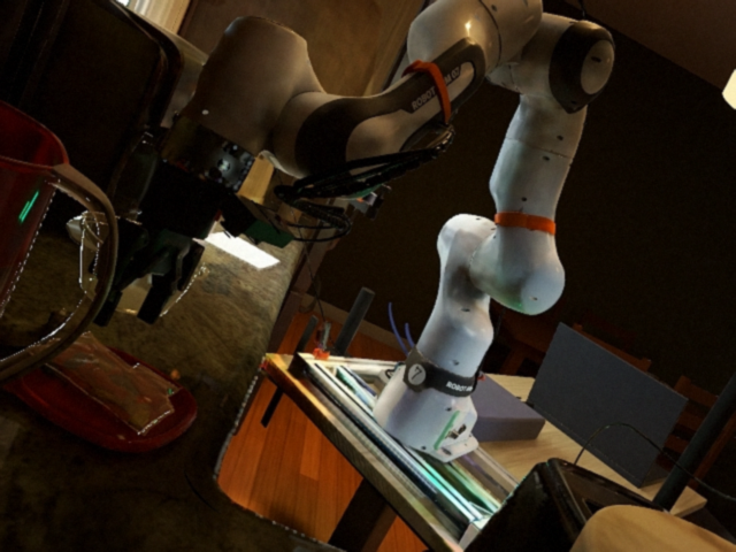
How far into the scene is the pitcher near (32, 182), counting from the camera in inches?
14.1 inches
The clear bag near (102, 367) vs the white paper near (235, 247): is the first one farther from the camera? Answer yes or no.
No
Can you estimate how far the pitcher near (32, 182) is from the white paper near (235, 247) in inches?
40.2 inches
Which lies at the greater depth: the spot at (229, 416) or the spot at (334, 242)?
The spot at (334, 242)
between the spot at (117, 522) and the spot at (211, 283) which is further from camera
The spot at (211, 283)
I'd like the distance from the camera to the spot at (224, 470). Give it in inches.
85.7 inches
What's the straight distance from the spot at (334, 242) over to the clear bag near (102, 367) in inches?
78.3 inches
